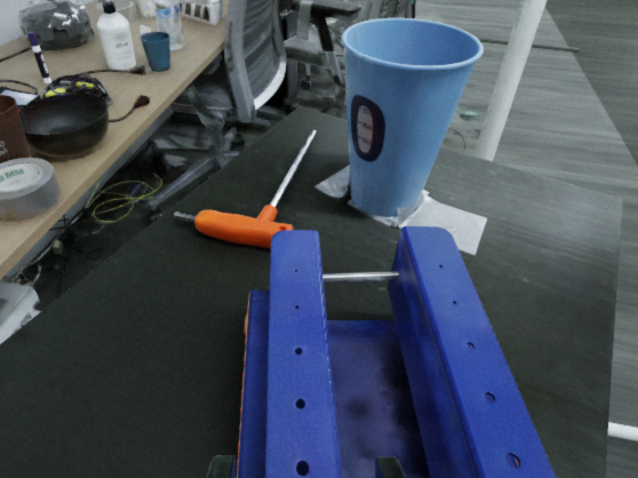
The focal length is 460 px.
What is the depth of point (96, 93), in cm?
103.5
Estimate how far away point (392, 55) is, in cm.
35.0
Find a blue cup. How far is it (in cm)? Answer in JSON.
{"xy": [414, 66], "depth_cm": 26.9}
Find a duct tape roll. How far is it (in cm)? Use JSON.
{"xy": [22, 201], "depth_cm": 71.5}
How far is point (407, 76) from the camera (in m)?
0.275
